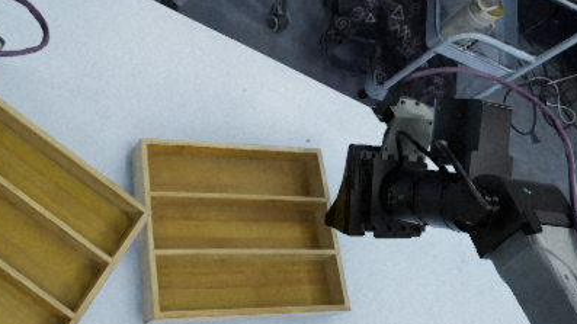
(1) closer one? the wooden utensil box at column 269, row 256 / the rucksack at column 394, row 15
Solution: The wooden utensil box
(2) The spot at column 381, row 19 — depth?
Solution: About 77.1 inches
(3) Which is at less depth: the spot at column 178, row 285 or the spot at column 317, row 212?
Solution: The spot at column 178, row 285
